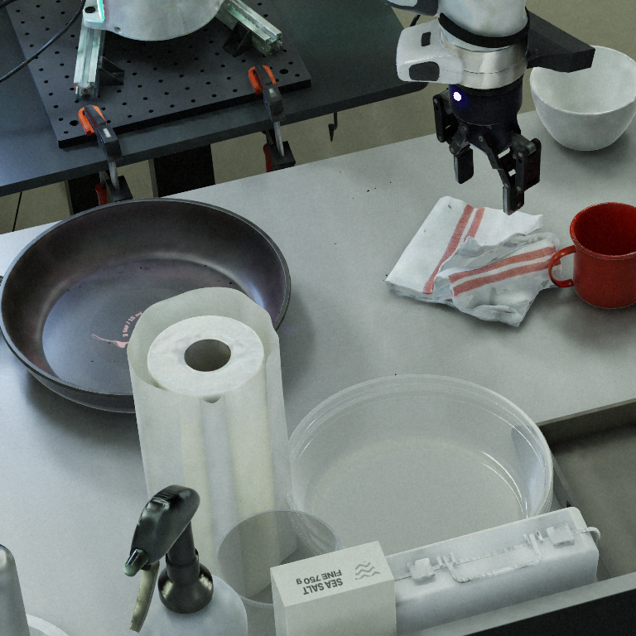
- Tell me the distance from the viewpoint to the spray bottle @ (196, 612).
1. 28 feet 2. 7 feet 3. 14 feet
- 2
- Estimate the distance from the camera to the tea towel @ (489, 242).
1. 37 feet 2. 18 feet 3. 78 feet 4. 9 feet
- 4
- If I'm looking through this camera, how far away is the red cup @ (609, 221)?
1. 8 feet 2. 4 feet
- 1
